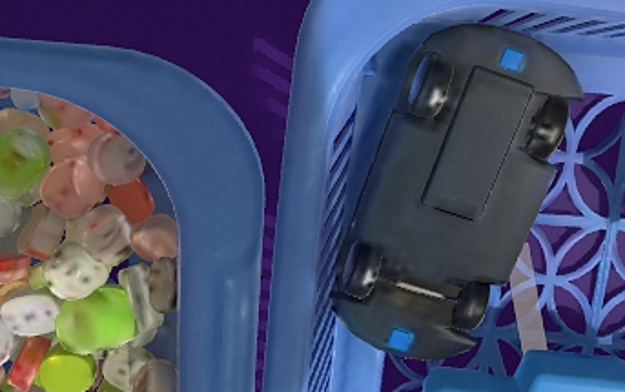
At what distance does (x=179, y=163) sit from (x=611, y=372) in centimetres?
9.7

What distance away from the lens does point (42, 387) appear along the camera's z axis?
0.185 meters

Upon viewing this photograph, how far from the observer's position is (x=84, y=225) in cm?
16.5

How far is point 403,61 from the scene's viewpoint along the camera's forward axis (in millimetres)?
164

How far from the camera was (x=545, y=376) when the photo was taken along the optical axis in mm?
163

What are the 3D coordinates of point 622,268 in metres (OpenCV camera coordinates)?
(0.066, 0.015, 0.175)

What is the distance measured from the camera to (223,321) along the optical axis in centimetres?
13.6

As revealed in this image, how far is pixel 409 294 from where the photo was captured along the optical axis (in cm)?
16.3

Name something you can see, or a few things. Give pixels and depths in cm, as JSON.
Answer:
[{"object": "black toy car", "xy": [452, 157], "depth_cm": 15.2}]

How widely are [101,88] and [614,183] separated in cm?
10.5

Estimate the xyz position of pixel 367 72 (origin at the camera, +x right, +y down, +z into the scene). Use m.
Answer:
(0.011, -0.025, 0.164)

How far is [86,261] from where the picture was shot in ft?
0.559

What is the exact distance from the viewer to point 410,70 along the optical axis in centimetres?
15.8

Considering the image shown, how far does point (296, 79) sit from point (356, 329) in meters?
0.061

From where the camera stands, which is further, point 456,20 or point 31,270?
point 31,270
